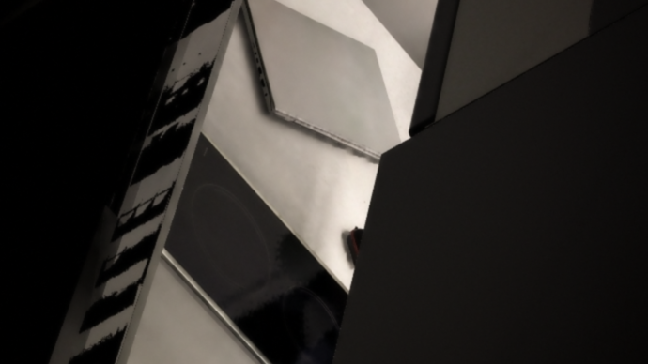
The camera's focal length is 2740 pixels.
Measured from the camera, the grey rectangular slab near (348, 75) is 441 cm away.
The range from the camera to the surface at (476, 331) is 280 cm.
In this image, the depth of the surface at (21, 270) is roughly 403 cm.
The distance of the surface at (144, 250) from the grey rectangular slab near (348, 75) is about 93 cm.
